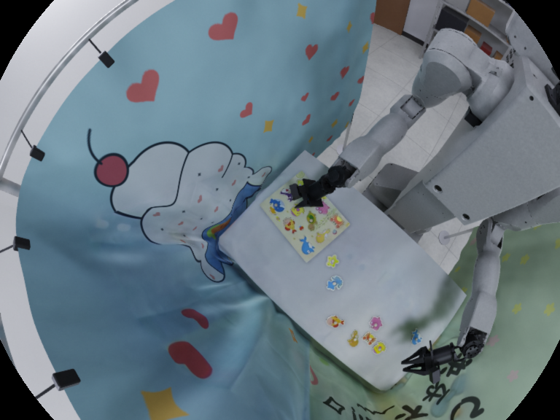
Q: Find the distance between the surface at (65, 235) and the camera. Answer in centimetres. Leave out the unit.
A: 21.9
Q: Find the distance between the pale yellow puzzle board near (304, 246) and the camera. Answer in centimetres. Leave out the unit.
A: 79.2
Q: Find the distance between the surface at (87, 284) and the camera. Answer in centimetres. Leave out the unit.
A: 18.9
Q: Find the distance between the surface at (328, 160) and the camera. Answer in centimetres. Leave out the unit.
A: 166.4
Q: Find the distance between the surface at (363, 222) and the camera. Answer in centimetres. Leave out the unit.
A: 78.3
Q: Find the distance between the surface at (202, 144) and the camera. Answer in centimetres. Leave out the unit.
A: 46.2
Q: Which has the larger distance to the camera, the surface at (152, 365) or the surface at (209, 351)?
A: surface at (209, 351)
